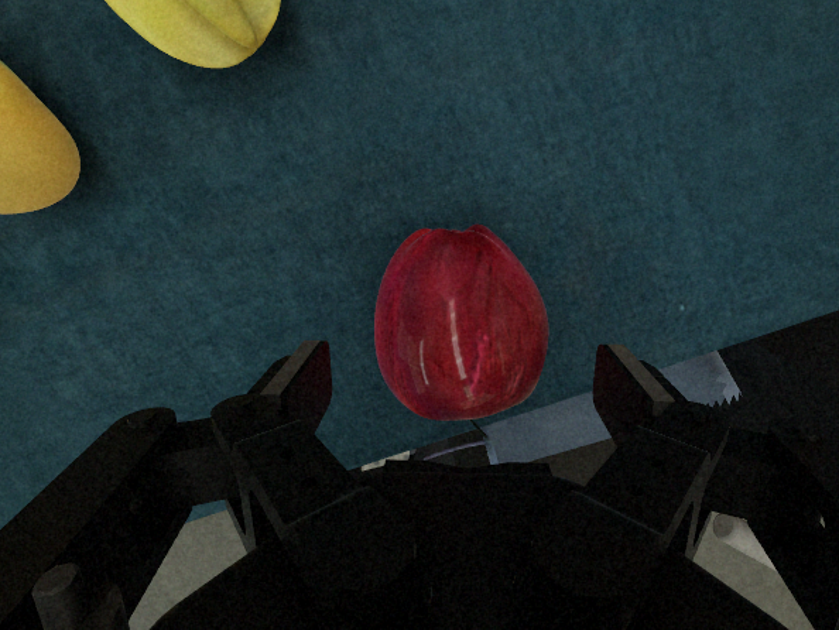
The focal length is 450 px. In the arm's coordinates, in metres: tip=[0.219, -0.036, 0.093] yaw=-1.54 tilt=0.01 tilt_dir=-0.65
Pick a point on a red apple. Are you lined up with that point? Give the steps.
Red apple: pixel (458, 342)
Going straight down, the gripper lands at: (460, 339)
Offset right in the image ≈ -0.001 m
Offset up in the image ≈ -0.001 m
Image right, in the arm's axes = (cos(yaw), sin(yaw)) = (cos(-1.54), sin(-1.54)) = (0.031, -1.000)
Image up, in the arm's axes = (-sin(yaw), cos(yaw)) = (1.000, 0.031)
Move = offset right × image right + offset up × image up = -0.001 × (0.031, -1.000) + (-0.001) × (1.000, 0.031) = (-0.001, 0.001) m
New position = tip + move = (0.219, -0.036) + (-0.001, 0.001) = (0.218, -0.035) m
Length of the move = √((-0.001)² + 0.001²) = 0.001 m
Lined up (within 0.02 m)? 0.001 < 0.02, so yes
